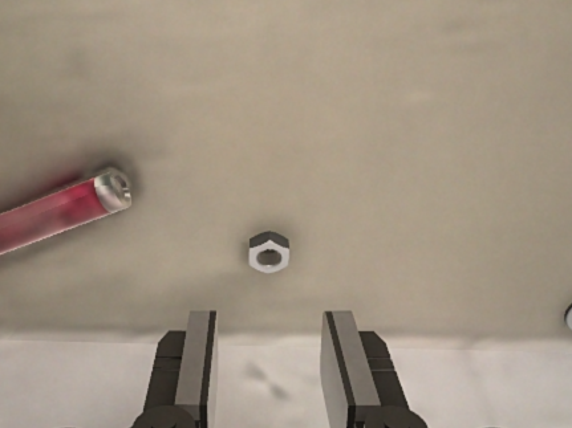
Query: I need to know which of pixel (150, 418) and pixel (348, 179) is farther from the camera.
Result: I'd go with pixel (348, 179).
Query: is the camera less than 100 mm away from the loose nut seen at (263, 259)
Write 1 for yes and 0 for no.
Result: 0
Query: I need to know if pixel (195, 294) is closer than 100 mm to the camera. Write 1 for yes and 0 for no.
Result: 0
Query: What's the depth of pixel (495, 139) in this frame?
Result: About 190 mm from the camera.
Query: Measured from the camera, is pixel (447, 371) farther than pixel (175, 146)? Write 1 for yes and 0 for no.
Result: 1
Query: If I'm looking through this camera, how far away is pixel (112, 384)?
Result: Depth: 225 mm.
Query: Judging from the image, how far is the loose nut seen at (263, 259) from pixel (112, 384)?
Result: It's about 68 mm.
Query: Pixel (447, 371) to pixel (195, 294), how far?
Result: roughly 91 mm
